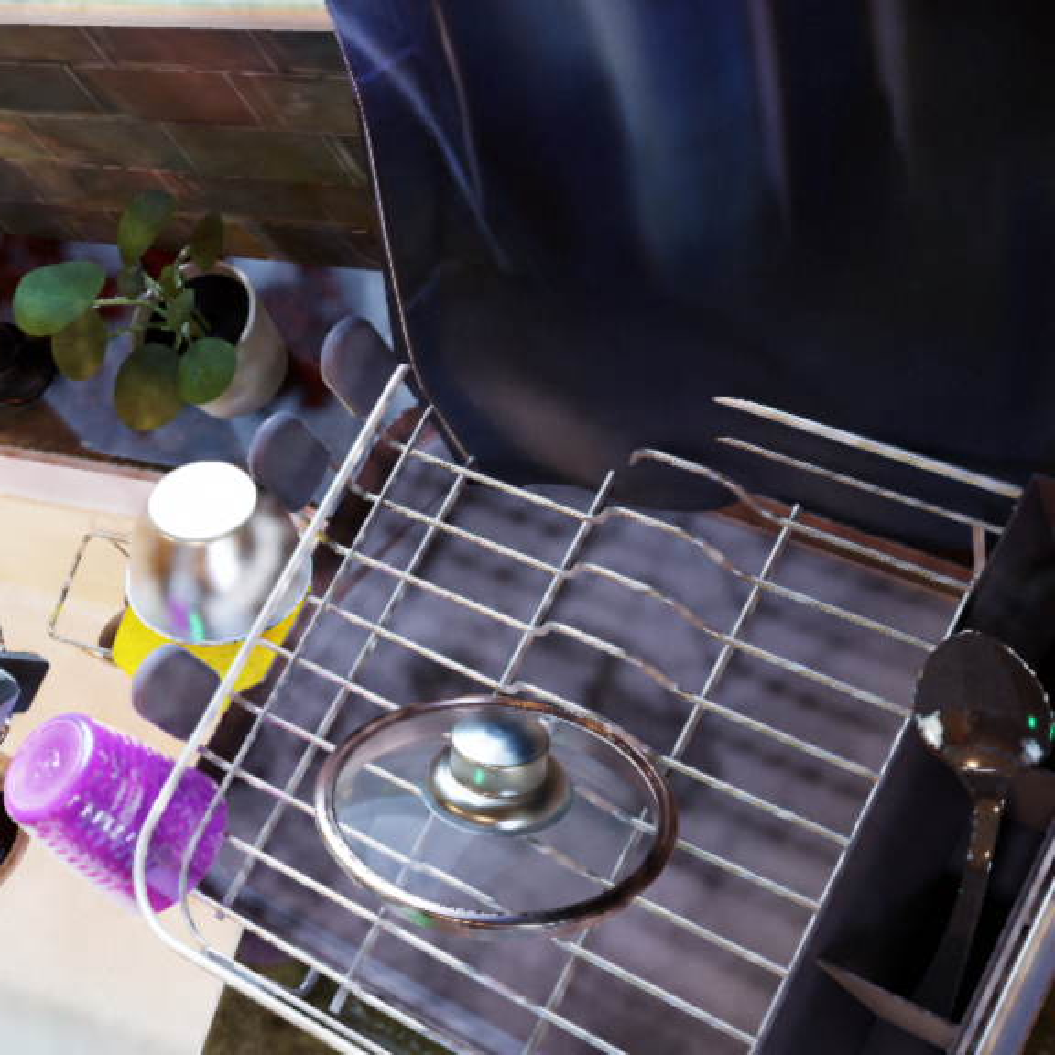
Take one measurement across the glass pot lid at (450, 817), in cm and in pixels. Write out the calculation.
Real span ≈ 15.4 cm
Edges: (315, 817), (679, 817)
Span in the image = 679 − 315 = 364 px
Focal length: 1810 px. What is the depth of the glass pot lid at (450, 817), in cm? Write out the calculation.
Depth = focal length × real span ÷ span in the image = 1810 × 15.4 ÷ 364 = 76.6 cm
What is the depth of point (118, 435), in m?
1.061
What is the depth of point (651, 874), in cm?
73.4
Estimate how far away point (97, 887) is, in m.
0.844
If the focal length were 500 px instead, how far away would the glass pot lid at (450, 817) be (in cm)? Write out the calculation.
Depth = focal length × real span ÷ span in the image = 500 × 15.4 ÷ 364 = 21.2 cm
